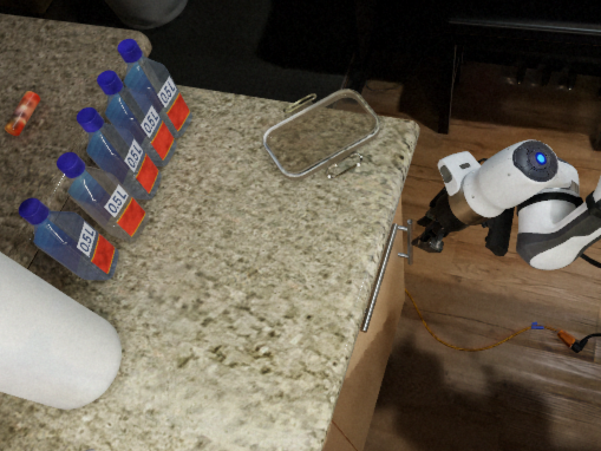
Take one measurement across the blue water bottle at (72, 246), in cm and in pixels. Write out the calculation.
True span ≈ 7.2 cm
Edges: (61, 263), (89, 224)
Span in the image = √((89 − 61)² + (263 − 224)²) = 48 px
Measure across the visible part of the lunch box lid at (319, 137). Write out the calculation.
True span ≈ 18.8 cm
Edges: (274, 162), (371, 109)
Span in the image = √((371 − 274)² + (162 − 109)²) = 111 px
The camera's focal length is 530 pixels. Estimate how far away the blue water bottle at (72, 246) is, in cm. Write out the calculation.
Distance = focal length × true span / span in the image = 530 × 7.2 / 48 = 79.5 cm
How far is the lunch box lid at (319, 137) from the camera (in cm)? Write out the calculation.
Distance = focal length × true span / span in the image = 530 × 18.8 / 111 = 89.8 cm
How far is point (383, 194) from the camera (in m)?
0.84
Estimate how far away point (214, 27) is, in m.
2.29
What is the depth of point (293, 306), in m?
0.78
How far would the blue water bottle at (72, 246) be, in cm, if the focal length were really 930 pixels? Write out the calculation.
Distance = focal length × true span / span in the image = 930 × 7.2 / 48 = 139.5 cm
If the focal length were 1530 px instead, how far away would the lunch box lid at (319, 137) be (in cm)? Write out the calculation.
Distance = focal length × true span / span in the image = 1530 × 18.8 / 111 = 259.1 cm
